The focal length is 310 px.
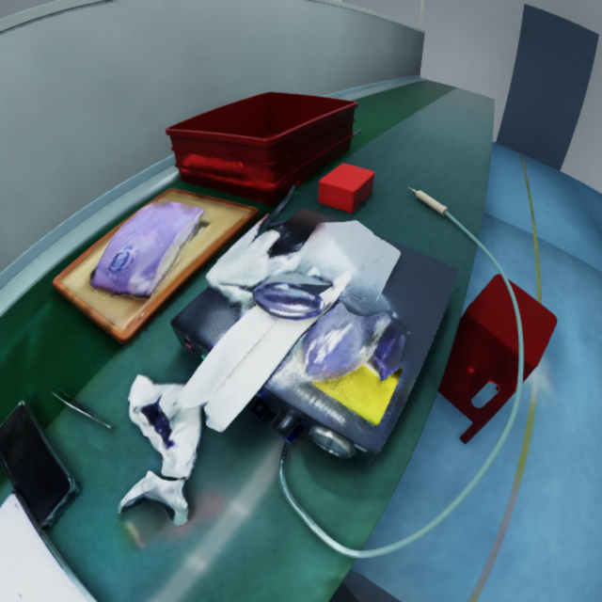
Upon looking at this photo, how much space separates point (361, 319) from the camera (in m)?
0.30

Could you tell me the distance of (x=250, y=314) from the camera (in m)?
0.30

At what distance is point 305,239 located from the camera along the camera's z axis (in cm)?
38.4

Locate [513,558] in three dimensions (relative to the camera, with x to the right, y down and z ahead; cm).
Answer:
(71.6, 86.8, 61.8)

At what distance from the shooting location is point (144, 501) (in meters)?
0.22

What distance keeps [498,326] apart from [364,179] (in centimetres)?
53.6

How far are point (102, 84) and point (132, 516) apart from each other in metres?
0.70

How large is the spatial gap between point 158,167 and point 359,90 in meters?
1.21

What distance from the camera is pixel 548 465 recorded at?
82.1 cm

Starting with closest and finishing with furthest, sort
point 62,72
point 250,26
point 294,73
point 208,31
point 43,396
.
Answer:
1. point 43,396
2. point 62,72
3. point 208,31
4. point 250,26
5. point 294,73

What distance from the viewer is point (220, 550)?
20.0 centimetres

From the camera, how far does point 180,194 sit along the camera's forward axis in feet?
1.83

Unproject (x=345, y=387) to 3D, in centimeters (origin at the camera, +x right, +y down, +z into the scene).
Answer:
(3.7, 7.2, 25.2)

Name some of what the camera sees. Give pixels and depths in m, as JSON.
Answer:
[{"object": "black phone", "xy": [55, 483], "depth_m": 0.209}, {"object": "crumpled stained tissue", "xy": [165, 424], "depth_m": 0.272}, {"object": "shiny purple oval dish", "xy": [300, 300], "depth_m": 0.306}, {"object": "red crate", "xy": [224, 144], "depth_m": 0.484}, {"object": "long white strip", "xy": [220, 395], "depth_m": 0.245}, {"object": "dark grey machine", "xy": [372, 403], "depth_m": 0.241}]

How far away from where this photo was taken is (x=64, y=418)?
0.27 m

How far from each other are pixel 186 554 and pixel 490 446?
1118mm

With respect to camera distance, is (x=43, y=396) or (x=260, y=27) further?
(x=260, y=27)
